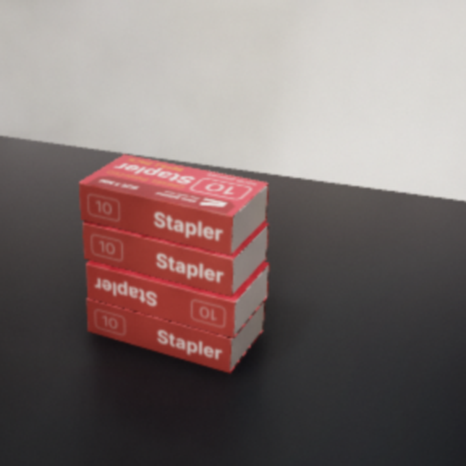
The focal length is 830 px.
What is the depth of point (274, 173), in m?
0.414
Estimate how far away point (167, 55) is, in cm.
40.6
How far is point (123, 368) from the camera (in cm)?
25.5
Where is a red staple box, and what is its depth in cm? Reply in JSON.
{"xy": [172, 193], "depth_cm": 24.4}
